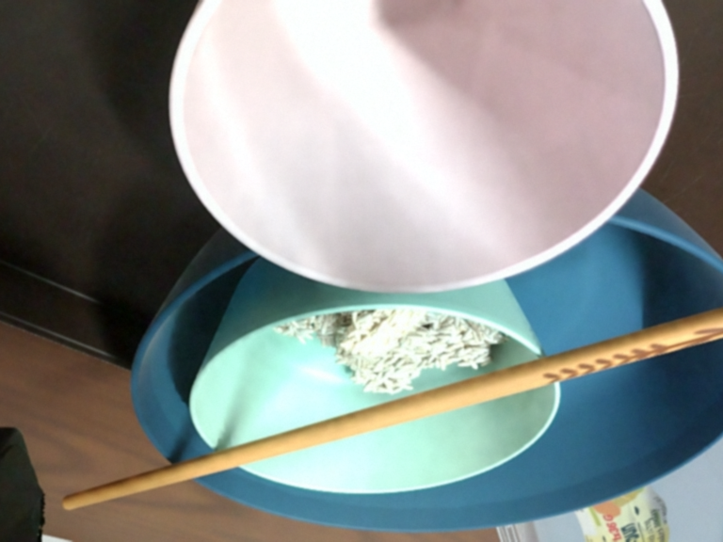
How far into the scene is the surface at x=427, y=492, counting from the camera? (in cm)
Roughly 33.2 cm from the viewpoint.
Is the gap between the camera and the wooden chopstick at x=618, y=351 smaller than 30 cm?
yes
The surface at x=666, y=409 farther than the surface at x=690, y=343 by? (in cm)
It's 8.1 cm farther away.
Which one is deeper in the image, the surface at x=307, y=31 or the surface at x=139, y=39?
Looks like the surface at x=139, y=39.
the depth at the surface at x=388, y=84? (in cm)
The surface at x=388, y=84 sits about 17.4 cm away.
